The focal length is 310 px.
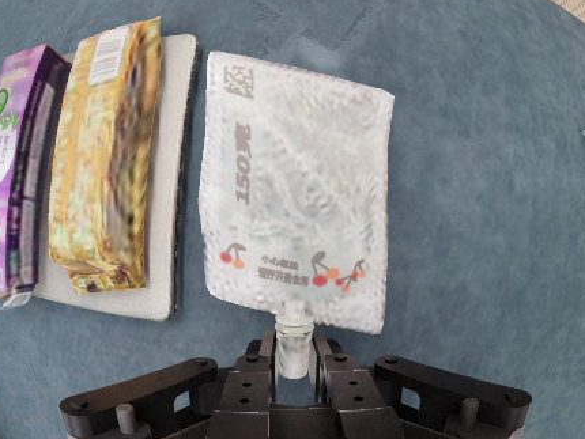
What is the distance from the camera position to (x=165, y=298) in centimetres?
18.4

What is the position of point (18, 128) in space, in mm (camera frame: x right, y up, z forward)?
(-190, 62, 145)

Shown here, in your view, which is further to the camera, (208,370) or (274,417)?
(208,370)

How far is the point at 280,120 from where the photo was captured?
12.3 cm

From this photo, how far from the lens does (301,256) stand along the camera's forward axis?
0.130 metres

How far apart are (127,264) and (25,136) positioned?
0.124m

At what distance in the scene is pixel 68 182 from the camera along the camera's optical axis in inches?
5.73

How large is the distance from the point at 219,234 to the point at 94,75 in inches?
5.33

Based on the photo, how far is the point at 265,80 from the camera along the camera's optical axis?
0.407 feet

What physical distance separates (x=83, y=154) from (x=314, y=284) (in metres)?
0.148

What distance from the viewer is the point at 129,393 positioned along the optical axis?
6.9cm

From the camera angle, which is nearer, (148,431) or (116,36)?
(148,431)

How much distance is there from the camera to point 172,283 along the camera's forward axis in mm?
185

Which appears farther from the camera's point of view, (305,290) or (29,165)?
(29,165)

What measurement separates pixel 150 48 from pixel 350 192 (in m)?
0.165

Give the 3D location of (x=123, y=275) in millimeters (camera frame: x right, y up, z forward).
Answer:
(-105, -35, 169)

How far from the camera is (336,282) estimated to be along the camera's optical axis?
13.3 centimetres

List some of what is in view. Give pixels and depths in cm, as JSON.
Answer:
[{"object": "purple box", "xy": [34, 91], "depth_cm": 15.2}, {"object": "white spouted pouch", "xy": [282, 185], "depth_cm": 12.2}, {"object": "golden yellow snack package", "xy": [117, 65], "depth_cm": 15.0}]
